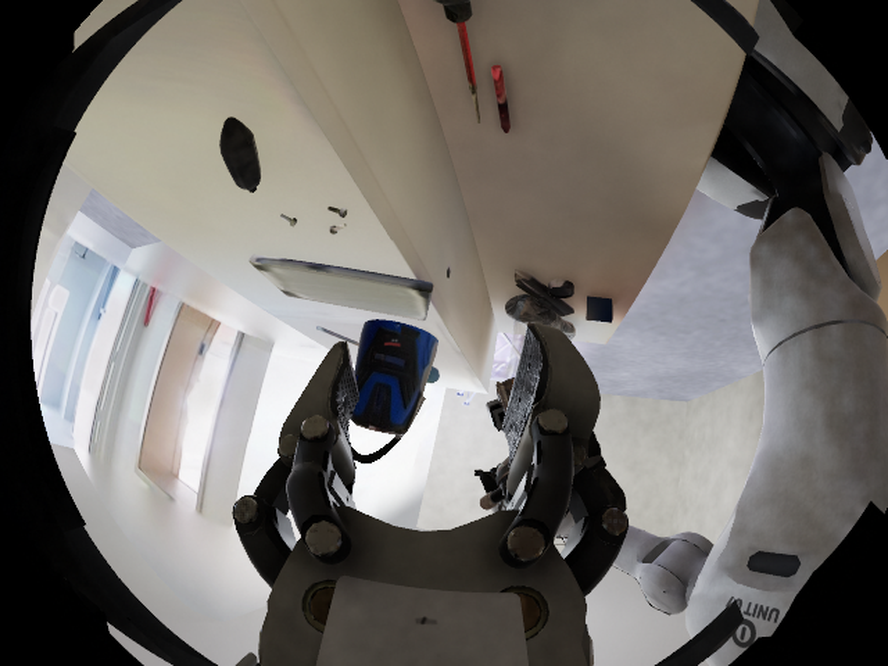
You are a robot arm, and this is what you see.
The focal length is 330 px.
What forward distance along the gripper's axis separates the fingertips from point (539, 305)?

Approx. 34.1 centimeters

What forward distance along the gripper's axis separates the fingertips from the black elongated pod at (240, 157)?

Approx. 5.2 centimeters

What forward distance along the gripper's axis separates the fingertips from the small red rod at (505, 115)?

Approx. 20.3 centimeters

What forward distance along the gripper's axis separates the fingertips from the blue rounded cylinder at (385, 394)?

Approx. 11.8 centimeters

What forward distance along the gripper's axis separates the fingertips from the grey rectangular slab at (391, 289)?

Approx. 12.2 centimeters

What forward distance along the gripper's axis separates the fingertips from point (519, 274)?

Approx. 32.8 centimeters

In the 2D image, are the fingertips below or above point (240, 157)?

Below

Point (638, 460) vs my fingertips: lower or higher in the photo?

Lower

